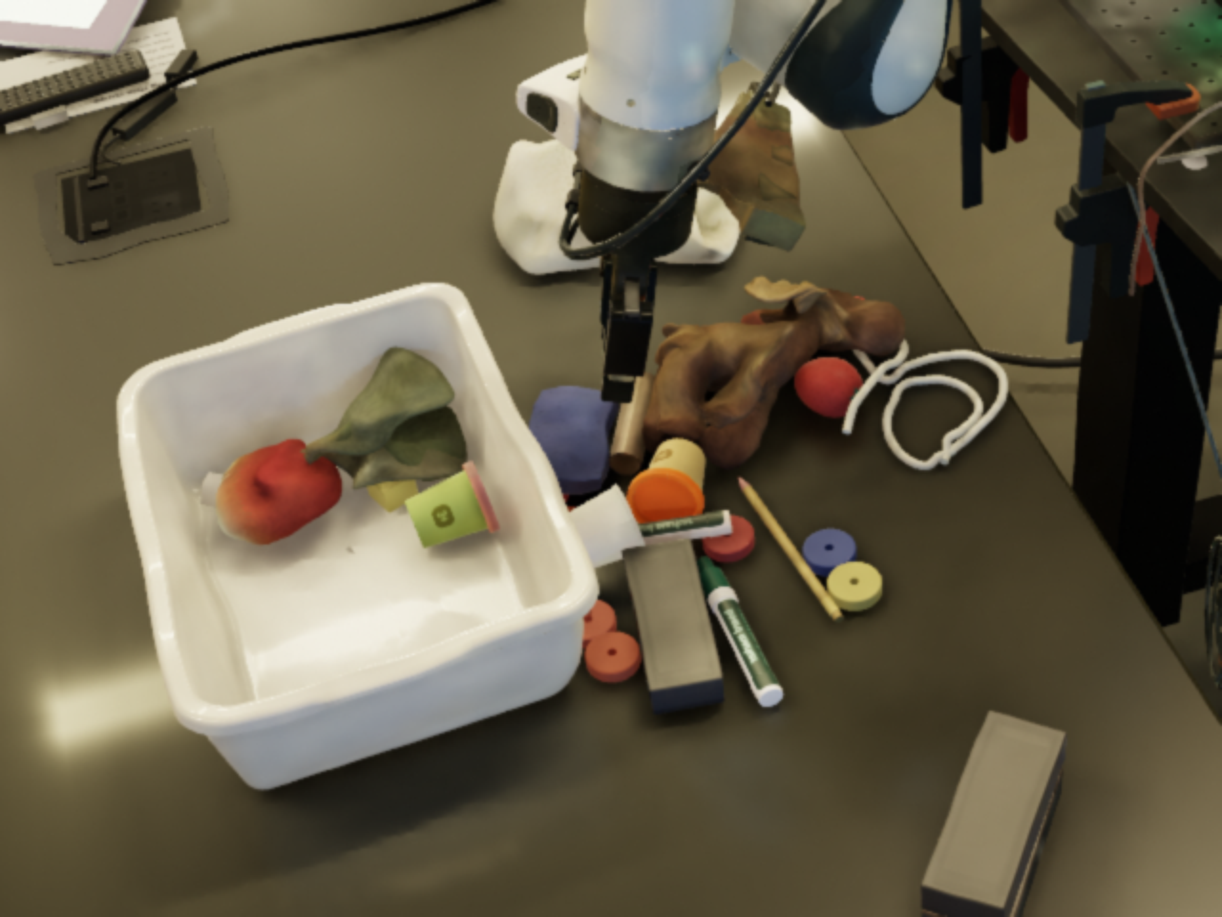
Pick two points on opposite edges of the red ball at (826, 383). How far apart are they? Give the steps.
Physical span ≈ 4.3 cm
Edges: (811, 409), (841, 359)
Span in the image = √((841 − 811)² + (409 − 359)²) = 58 px
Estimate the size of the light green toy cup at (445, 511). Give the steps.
Physical span ≈ 4.8 cm
Edges: (414, 524), (477, 499)
Span in the image = √((477 − 414)² + (524 − 499)²) = 68 px
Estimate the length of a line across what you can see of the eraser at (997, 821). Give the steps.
Physical span ≈ 5.2 cm
Edges: (950, 805), (1038, 836)
Span in the image = √((1038 − 950)² + (836 − 805)²) = 93 px
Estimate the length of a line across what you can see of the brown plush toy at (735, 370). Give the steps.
Physical span ≈ 19.4 cm
Edges: (643, 439), (841, 292)
Span in the image = √((841 − 643)² + (439 − 292)²) = 247 px
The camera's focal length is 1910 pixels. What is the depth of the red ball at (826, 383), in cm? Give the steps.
Distance = focal length × physical span / span in the image = 1910 × 4.3 / 58 = 141.6 cm
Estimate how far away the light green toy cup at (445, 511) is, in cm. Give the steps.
Distance = focal length × physical span / span in the image = 1910 × 4.8 / 68 = 134.8 cm
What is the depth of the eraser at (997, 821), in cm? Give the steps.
Distance = focal length × physical span / span in the image = 1910 × 5.2 / 93 = 106.8 cm
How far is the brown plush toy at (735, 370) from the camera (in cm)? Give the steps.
Distance = focal length × physical span / span in the image = 1910 × 19.4 / 247 = 150.0 cm
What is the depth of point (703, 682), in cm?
122.4
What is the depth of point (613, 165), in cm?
116.5
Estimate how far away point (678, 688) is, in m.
1.224
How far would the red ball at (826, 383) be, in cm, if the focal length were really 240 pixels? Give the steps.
Distance = focal length × physical span / span in the image = 240 × 4.3 / 58 = 17.8 cm
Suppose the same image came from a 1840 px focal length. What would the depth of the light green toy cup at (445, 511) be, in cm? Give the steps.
Distance = focal length × physical span / span in the image = 1840 × 4.8 / 68 = 129.9 cm
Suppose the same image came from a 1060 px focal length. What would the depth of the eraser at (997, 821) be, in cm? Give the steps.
Distance = focal length × physical span / span in the image = 1060 × 5.2 / 93 = 59.3 cm
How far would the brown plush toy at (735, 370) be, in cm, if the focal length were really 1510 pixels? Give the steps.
Distance = focal length × physical span / span in the image = 1510 × 19.4 / 247 = 118.6 cm
